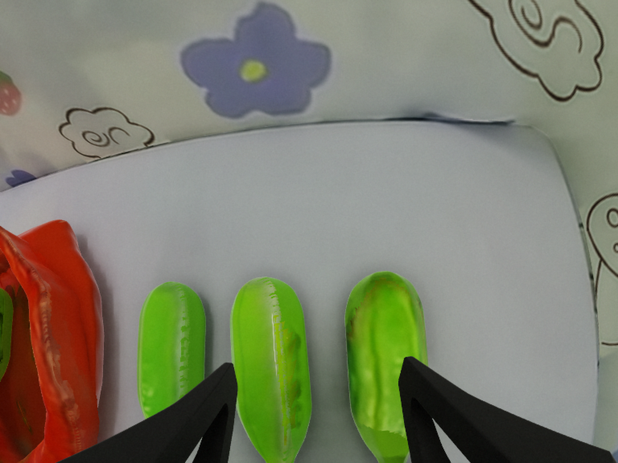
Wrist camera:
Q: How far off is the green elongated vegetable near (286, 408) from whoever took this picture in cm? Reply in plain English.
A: It's roughly 13.7 centimetres from the lens.
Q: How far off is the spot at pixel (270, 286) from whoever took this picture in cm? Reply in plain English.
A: It's roughly 16.6 centimetres from the lens.
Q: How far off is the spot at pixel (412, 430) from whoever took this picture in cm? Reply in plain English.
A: It's roughly 7.6 centimetres from the lens.
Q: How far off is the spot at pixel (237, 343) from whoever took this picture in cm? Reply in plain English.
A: It's roughly 15.2 centimetres from the lens.
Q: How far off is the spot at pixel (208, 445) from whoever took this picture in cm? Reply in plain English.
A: It's roughly 7.3 centimetres from the lens.
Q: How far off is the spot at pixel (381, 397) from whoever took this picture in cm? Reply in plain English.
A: It's roughly 13.2 centimetres from the lens.
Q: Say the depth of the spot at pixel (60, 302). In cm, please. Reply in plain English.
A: Roughly 15.5 centimetres from the viewpoint.
